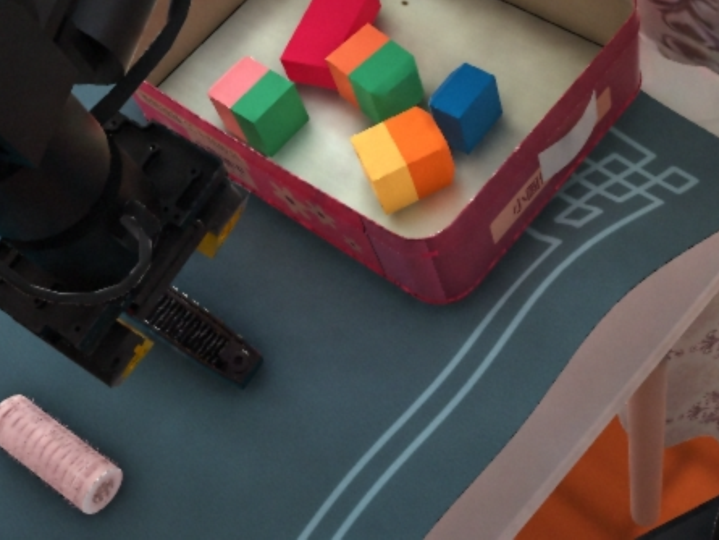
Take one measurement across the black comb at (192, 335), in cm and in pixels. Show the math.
True size ~ 2.5 cm
Endpoints: (181, 353), (209, 312)
Size in the image = sqrt((209 - 181)**2 + (353 - 312)**2) = 50 px
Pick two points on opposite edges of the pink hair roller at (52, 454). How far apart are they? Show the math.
True size ~ 2.7 cm
Endpoints: (37, 475), (71, 430)
Size in the image = sqrt((71 - 37)**2 + (475 - 430)**2) = 56 px
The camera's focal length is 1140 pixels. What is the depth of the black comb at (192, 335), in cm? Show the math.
Depth = focal length * true size / size in the image = 1140 * 2.5 / 50 = 57.0 cm
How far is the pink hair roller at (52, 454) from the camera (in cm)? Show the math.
Depth = focal length * true size / size in the image = 1140 * 2.7 / 56 = 55.0 cm
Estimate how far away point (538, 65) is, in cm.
63.6
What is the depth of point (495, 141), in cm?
61.4
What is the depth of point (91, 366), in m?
0.497
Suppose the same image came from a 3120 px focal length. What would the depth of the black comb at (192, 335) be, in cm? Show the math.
Depth = focal length * true size / size in the image = 3120 * 2.5 / 50 = 156.0 cm
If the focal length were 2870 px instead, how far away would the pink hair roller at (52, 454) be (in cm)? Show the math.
Depth = focal length * true size / size in the image = 2870 * 2.7 / 56 = 138.4 cm
